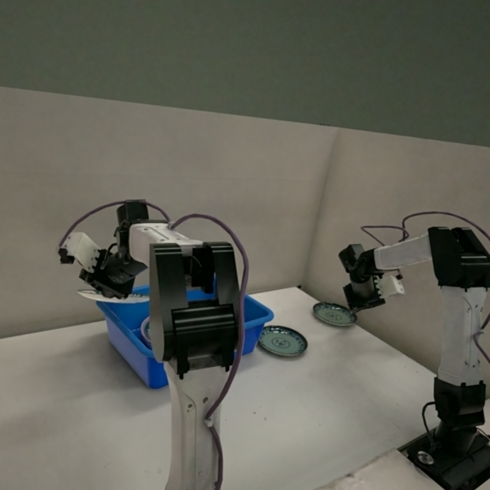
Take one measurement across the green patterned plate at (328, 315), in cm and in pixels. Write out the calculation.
Physical size ≈ 15.0 cm
Opposite edges: (312, 307), (356, 320)
Size in the image = √((356 − 312)² + (320 − 307)²) = 46 px
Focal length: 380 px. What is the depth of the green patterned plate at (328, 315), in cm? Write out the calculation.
Depth = focal length × physical size / size in the image = 380 × 15.0 / 46 = 123.9 cm
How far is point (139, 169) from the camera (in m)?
1.04
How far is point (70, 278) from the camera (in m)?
1.06
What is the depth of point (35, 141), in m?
0.89
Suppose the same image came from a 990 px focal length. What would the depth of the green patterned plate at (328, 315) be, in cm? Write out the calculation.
Depth = focal length × physical size / size in the image = 990 × 15.0 / 46 = 322.8 cm
